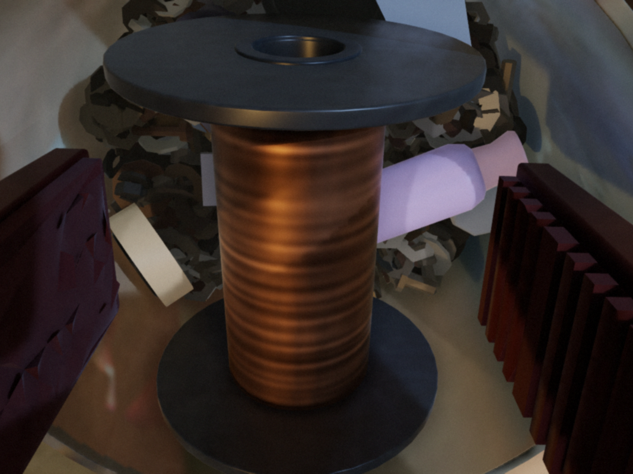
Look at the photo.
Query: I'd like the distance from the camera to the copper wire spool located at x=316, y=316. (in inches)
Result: The depth is 4 in.
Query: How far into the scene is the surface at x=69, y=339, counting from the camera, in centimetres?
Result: It's about 7 cm away.
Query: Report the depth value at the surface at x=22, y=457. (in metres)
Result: I'd say 0.05 m.
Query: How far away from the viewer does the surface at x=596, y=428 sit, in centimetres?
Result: Its depth is about 5 cm.
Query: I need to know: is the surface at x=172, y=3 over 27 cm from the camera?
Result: no
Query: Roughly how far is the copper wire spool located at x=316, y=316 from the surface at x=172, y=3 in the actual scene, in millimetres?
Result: Roughly 64 mm.
